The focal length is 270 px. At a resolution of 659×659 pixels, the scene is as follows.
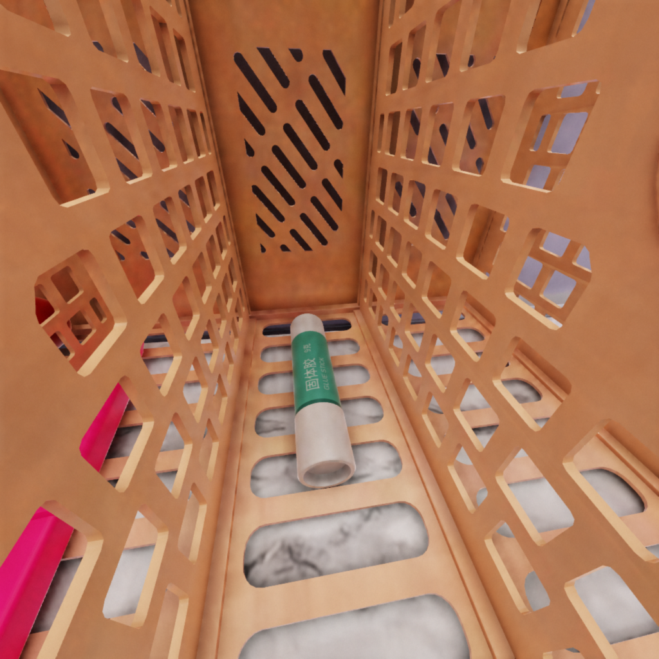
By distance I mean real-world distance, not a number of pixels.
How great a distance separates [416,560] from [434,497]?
0.020 meters

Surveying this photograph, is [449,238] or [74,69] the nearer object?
[74,69]

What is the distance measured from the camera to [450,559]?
83 millimetres

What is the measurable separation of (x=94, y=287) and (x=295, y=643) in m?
0.184

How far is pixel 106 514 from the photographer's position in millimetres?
41

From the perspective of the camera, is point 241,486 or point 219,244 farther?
point 219,244

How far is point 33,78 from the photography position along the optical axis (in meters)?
0.110

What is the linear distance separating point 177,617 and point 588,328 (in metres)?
0.104

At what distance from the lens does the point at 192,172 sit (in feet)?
0.310

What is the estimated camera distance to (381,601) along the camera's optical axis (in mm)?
76

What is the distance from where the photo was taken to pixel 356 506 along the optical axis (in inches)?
3.74

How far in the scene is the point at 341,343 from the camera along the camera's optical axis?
174 mm

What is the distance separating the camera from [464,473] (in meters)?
0.104

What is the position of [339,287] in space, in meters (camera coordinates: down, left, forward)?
(-0.029, -0.007, 0.189)

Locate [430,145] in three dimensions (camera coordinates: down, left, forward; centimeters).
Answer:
(-9.9, -5.5, 14.5)

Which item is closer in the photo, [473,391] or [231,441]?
[231,441]

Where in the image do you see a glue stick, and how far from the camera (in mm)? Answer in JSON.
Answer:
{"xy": [323, 469], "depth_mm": 99}

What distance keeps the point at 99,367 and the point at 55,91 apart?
0.043m

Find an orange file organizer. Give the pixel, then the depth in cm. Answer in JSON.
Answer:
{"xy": [619, 161], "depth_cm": 3.7}
